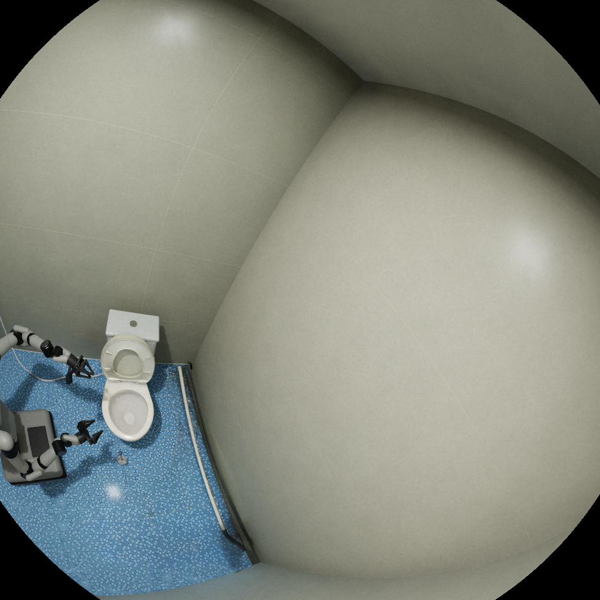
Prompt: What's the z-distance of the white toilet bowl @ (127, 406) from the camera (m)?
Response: ~1.360 metres

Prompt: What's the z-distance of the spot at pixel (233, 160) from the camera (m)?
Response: ~1.049 metres

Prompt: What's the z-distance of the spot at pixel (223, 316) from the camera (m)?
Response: ~1.702 metres

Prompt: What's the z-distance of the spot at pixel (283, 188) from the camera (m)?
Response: ~1.281 metres

